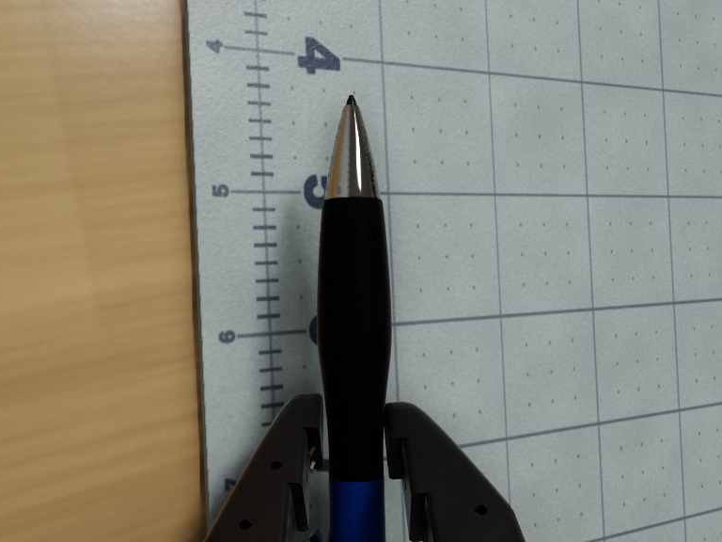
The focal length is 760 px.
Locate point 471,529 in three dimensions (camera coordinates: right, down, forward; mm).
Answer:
(15, 34, 101)

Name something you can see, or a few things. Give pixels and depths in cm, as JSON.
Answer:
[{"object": "pen", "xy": [348, 381], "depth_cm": 11.7}]

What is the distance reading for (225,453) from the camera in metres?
0.132

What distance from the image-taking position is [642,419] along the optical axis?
0.176m

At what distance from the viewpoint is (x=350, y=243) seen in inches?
4.65

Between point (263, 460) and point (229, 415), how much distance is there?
0.024 m

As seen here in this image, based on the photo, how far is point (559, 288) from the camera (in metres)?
0.166

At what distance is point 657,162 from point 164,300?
0.392ft

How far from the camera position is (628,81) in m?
0.177

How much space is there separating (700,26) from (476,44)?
0.226ft

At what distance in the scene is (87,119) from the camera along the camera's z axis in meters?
0.126

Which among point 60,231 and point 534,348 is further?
point 534,348

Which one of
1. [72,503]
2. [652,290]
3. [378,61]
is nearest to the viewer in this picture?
[72,503]

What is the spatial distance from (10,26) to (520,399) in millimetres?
118

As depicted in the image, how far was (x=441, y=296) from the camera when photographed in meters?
0.152

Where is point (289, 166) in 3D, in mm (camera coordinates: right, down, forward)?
(-13, -19, 139)

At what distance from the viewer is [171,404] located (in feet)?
0.429
